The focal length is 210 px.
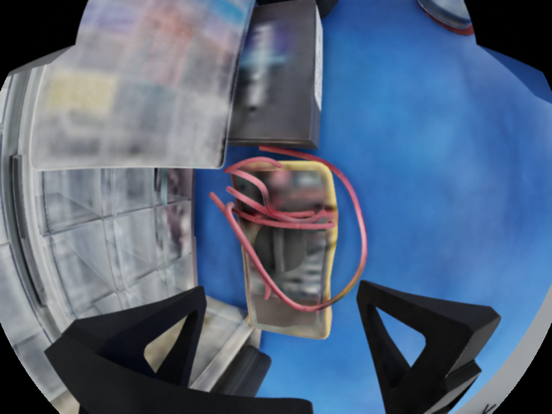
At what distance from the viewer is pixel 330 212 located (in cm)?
14.8

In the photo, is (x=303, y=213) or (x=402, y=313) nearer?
(x=402, y=313)

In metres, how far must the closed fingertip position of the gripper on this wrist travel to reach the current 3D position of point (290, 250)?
0.055

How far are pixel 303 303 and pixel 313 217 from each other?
0.082 metres

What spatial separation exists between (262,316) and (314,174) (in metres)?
0.143

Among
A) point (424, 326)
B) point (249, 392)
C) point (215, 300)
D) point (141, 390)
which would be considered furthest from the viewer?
point (215, 300)

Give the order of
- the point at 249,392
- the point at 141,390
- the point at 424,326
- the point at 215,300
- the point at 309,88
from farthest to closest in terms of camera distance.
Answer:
the point at 215,300
the point at 249,392
the point at 309,88
the point at 424,326
the point at 141,390

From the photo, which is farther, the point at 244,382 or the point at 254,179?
the point at 244,382

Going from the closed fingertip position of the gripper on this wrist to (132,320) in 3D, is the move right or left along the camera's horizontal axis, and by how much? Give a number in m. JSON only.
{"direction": "left", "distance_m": 0.050}

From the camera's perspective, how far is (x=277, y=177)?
0.510 feet

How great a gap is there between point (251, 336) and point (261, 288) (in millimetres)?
109

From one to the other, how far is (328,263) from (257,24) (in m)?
0.215

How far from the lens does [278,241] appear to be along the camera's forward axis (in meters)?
0.155

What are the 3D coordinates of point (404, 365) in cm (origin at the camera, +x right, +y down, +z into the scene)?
(6.0, 7.4, 6.3)

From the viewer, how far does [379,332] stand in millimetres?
80

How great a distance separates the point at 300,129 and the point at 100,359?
15.4 centimetres

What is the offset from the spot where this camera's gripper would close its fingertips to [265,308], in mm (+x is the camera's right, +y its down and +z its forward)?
(-13, 48, 74)

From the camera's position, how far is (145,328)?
0.050 m

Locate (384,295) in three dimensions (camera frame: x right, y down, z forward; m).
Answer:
(0.048, 0.039, 0.077)

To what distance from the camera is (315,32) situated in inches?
4.78

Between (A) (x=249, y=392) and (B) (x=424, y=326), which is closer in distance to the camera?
(B) (x=424, y=326)

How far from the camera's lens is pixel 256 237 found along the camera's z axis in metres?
0.168

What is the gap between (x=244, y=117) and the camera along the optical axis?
0.147 m

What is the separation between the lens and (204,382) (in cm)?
11.9

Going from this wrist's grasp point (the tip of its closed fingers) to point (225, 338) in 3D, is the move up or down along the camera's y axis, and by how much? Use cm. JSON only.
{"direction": "down", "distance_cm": 8.6}

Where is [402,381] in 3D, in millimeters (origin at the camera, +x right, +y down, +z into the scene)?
(50, 69, 49)

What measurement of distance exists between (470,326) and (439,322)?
0.041 feet
